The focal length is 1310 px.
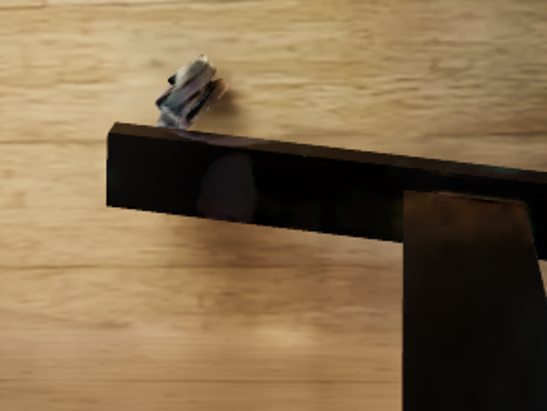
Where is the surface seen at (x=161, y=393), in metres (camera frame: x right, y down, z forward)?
(-0.118, 0.197, 1.378)

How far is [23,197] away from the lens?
130.3 cm

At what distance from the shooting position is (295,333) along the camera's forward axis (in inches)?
52.63

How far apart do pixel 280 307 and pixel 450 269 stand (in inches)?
14.35

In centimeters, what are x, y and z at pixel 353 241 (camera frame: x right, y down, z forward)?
(7.9, 3.6, 129.1)

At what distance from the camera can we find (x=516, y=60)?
1206mm

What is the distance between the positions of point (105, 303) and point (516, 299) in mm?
524

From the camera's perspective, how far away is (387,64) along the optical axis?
3.996 ft

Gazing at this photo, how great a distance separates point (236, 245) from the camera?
1.304m

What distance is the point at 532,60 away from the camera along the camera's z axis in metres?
1.205

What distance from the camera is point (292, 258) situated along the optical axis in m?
1.304

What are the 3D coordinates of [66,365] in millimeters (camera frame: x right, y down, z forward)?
(-217, 167, 1375)

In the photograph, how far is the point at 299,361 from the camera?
53.11 inches

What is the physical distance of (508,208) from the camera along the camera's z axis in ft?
3.669
